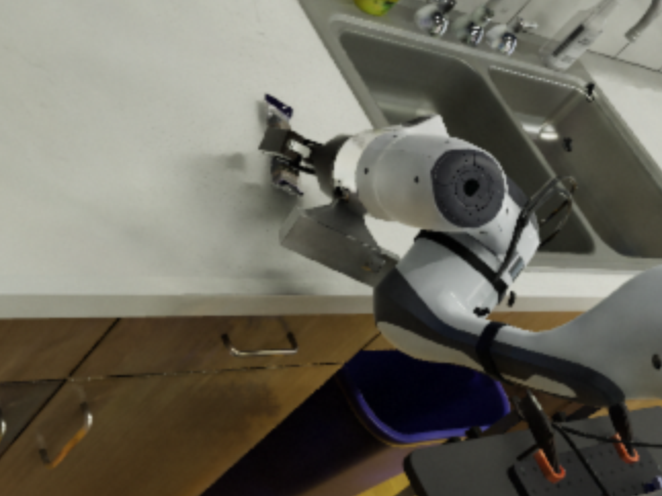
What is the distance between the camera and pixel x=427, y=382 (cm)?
From where the picture was taken, pixel x=427, y=382 is about 204 cm away.
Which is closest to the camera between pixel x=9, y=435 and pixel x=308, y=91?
Out of pixel x=9, y=435 and pixel x=308, y=91, closest to the camera is pixel x=9, y=435.
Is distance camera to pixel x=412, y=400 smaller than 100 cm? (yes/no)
No.
